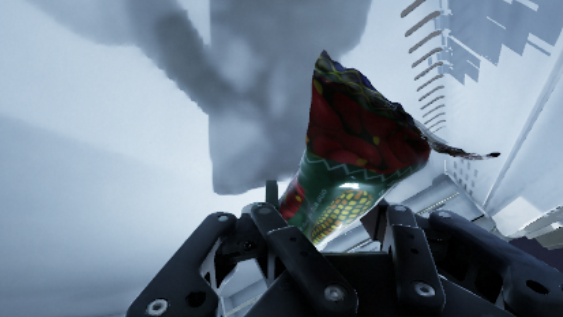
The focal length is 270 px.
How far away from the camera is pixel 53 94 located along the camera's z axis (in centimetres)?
11.9

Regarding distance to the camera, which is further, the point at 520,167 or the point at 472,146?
the point at 472,146

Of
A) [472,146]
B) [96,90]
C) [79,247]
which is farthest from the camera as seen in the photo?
[472,146]

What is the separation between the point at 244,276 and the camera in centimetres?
50.6

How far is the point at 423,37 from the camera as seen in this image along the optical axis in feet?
0.576

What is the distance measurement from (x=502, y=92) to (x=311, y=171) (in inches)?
5.35

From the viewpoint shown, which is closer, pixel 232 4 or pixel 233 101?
pixel 232 4

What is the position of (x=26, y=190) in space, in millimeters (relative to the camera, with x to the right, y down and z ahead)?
(-146, 19, 154)

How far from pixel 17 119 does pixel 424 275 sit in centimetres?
17.4

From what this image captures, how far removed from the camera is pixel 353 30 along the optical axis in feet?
0.499

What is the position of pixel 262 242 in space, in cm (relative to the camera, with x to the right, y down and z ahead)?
(-0.9, 3.9, 12.1)

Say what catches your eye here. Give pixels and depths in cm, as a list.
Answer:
- red green food packet (326, 197): 11.5 cm

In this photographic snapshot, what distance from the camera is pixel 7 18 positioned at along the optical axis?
94 mm

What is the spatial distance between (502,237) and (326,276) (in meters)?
0.480

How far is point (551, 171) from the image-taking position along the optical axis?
176 millimetres

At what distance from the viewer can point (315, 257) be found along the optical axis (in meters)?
0.086

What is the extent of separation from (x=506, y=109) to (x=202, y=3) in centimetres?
18.5

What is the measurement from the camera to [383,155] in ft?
0.329
